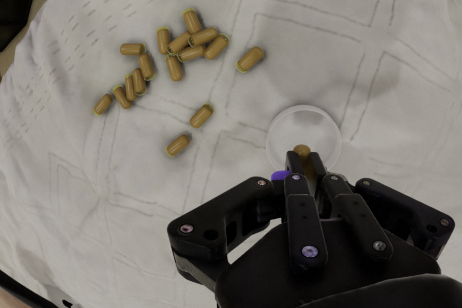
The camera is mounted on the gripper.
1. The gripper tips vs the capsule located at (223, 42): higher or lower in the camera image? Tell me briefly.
In the camera image, the gripper tips appear lower than the capsule located at (223, 42).
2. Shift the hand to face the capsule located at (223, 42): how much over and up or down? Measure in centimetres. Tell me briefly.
I'd say 6.2 cm to the left and 8.7 cm up.
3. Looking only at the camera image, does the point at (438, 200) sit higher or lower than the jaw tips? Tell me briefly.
In the camera image, the point at (438, 200) appears lower than the jaw tips.
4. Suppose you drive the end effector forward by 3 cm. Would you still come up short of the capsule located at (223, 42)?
yes
